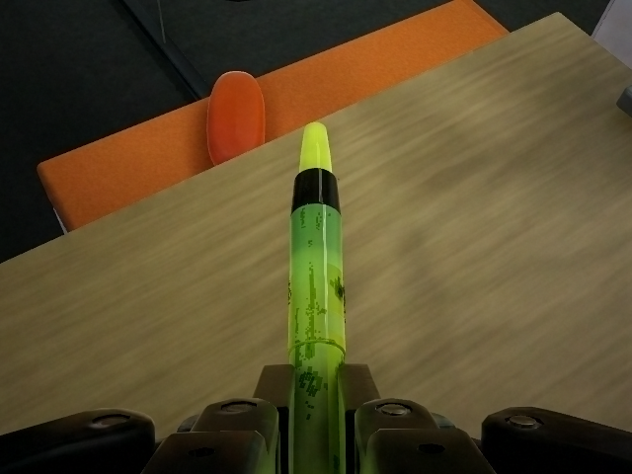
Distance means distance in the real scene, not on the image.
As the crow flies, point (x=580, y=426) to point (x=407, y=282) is 5.4 inches.
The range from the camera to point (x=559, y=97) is 11.3 inches.
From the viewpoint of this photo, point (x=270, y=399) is 4.6 inches away.
